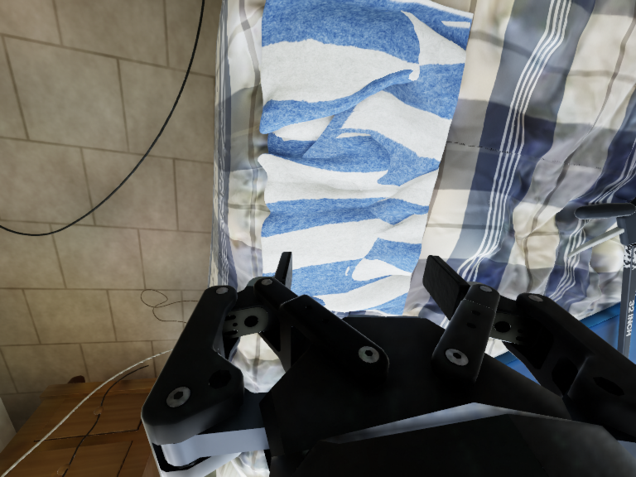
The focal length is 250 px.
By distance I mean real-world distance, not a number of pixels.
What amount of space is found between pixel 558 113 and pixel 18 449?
1858 millimetres

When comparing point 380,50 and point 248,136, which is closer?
point 380,50

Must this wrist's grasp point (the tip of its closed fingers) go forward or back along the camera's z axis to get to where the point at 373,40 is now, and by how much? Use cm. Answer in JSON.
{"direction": "forward", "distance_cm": 13.9}

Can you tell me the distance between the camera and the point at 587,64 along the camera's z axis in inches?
16.43

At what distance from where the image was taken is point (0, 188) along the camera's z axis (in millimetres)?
884

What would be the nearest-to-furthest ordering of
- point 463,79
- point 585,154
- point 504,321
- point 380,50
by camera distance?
1. point 504,321
2. point 380,50
3. point 463,79
4. point 585,154

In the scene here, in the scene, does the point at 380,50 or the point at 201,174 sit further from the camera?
the point at 201,174

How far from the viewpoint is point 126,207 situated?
988mm

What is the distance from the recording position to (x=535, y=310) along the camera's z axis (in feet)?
0.336

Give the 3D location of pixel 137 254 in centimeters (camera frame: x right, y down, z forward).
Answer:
(-77.4, 6.9, 106.6)

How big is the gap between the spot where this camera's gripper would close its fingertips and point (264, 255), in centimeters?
27.3

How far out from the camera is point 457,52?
0.340 meters

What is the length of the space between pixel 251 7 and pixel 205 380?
0.436m

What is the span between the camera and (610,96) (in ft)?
1.422

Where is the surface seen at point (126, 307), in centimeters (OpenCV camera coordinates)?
(-88.2, 31.8, 114.7)

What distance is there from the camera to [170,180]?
3.222 ft

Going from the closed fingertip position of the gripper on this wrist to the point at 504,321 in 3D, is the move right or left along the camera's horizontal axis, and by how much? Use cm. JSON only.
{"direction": "right", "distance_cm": 5.6}

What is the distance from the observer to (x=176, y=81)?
2.850 ft

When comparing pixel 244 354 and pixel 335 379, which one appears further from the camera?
pixel 244 354

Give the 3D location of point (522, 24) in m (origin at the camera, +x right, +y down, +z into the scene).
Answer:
(0.299, -0.314, 0.365)

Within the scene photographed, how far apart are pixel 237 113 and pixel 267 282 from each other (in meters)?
0.387

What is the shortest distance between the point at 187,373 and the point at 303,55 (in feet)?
1.212

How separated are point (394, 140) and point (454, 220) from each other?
20.9 centimetres

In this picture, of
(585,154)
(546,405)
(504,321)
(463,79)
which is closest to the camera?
(546,405)

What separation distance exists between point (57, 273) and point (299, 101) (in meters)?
1.304

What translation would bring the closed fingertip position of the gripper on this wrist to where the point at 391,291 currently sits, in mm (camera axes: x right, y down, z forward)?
(115, 90, 309)

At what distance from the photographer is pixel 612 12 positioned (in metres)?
0.393
